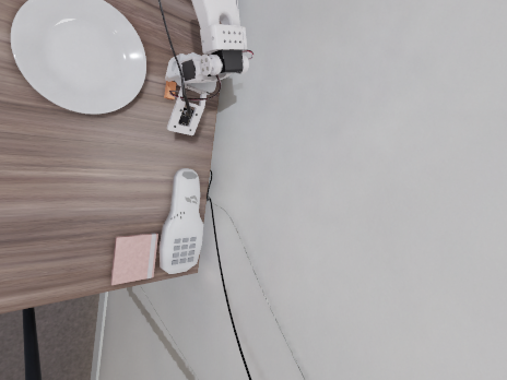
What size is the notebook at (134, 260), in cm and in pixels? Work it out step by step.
Actual size ≈ 8.6 cm
Edges: (132, 281), (137, 234)
Size in the image = sqrt((137 - 132)^2 + (281 - 234)^2) = 47 px
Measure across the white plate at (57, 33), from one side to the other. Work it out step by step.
Actual size ≈ 17.1 cm
Edges: (38, 91), (118, 11)
Size in the image = sqrt((118 - 38)^2 + (91 - 11)^2) = 113 px
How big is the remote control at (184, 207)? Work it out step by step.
Actual size ≈ 20.6 cm
Edges: (177, 272), (189, 169)
Size in the image = sqrt((189 - 177)^2 + (272 - 169)^2) = 104 px
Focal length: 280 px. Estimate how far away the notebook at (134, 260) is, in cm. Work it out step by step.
Depth = focal length * actual size / size in the image = 280 * 8.6 / 47 = 51.2 cm
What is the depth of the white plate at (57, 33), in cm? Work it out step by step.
Depth = focal length * actual size / size in the image = 280 * 17.1 / 113 = 42.4 cm
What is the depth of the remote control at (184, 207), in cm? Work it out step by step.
Depth = focal length * actual size / size in the image = 280 * 20.6 / 104 = 55.5 cm
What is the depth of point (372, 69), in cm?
34.9
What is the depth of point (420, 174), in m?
0.299
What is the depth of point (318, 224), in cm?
39.2
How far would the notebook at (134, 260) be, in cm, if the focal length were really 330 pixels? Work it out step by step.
Depth = focal length * actual size / size in the image = 330 * 8.6 / 47 = 60.4 cm
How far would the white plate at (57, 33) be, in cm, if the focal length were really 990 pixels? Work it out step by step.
Depth = focal length * actual size / size in the image = 990 * 17.1 / 113 = 149.8 cm
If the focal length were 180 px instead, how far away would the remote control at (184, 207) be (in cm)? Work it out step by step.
Depth = focal length * actual size / size in the image = 180 * 20.6 / 104 = 35.7 cm
